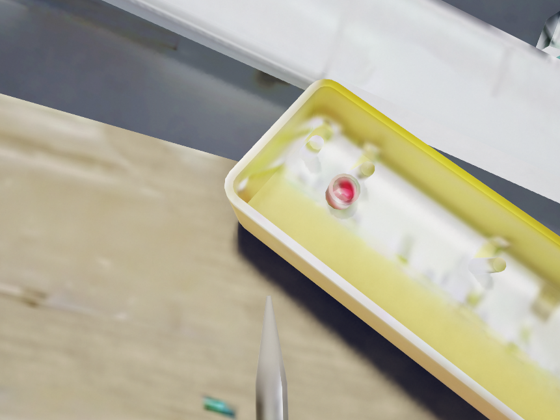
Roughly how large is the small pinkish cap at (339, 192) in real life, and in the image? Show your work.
Real size ~ 1.4 cm
Endpoints: (328, 204), (355, 178)
Size in pixels = sqrt((355 - 328)**2 + (204 - 178)**2) = 37 px
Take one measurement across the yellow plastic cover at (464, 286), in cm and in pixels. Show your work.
Real size ~ 6.1 cm
Endpoints: (410, 357), (524, 211)
Size in pixels = sqrt((524 - 410)**2 + (357 - 211)**2) = 185 px
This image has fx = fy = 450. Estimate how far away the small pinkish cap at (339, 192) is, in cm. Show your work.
Depth = focal length * real size / size in pixels = 450 * 1.4 / 37 = 17.0 cm
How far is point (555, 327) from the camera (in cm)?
16.8
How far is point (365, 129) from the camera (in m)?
0.156
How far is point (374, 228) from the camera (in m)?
0.167
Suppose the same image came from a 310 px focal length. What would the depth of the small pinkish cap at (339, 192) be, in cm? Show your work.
Depth = focal length * real size / size in pixels = 310 * 1.4 / 37 = 11.7 cm
